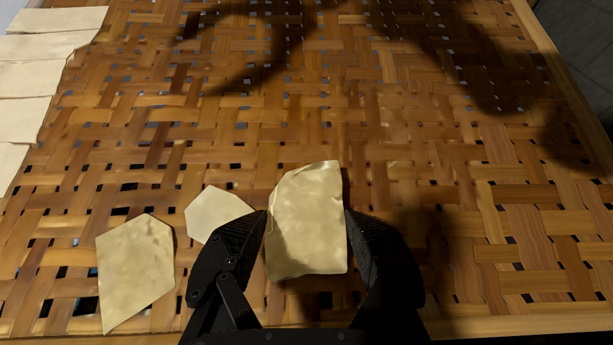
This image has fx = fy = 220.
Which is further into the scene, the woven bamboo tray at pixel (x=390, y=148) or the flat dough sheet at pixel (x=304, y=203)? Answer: the woven bamboo tray
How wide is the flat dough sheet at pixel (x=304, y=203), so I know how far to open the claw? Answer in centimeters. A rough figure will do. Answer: approximately 7 cm
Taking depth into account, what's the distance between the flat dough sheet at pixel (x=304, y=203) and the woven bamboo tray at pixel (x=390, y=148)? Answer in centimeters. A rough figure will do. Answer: approximately 13 cm
